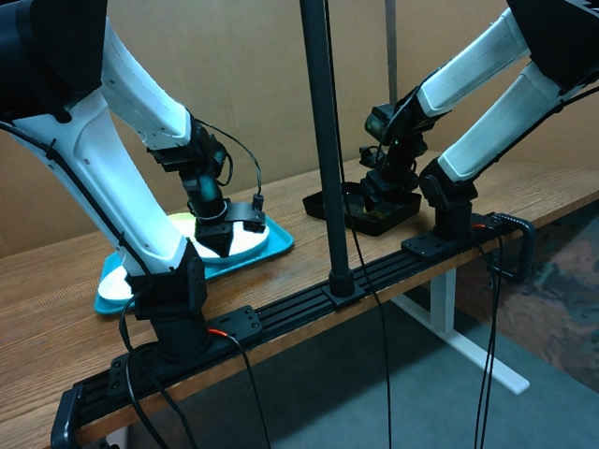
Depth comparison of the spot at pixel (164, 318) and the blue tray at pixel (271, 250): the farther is the blue tray at pixel (271, 250).
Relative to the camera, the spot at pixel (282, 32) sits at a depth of 109.4 cm.
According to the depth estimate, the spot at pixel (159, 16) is 93.8 cm from the camera.
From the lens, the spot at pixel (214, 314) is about 53.5 cm away.
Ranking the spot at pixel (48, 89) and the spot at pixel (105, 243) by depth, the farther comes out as the spot at pixel (105, 243).
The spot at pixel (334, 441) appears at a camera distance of 101.8 cm.
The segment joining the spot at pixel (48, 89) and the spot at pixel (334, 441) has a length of 116.3 cm.
